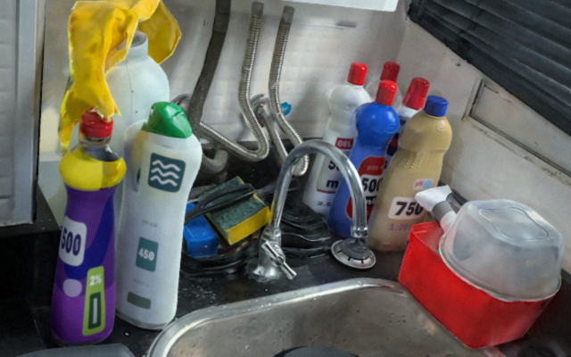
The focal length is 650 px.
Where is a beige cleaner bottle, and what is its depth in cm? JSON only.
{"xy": [396, 214], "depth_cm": 97.8}
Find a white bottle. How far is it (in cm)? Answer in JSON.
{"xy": [156, 216], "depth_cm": 67.9}
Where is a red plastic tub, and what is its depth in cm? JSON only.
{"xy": [498, 320], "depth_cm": 79.8}
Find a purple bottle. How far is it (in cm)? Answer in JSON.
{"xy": [72, 317], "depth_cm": 67.1}
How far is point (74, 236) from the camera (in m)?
0.639
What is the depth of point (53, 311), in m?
0.684
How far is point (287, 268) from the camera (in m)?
0.838
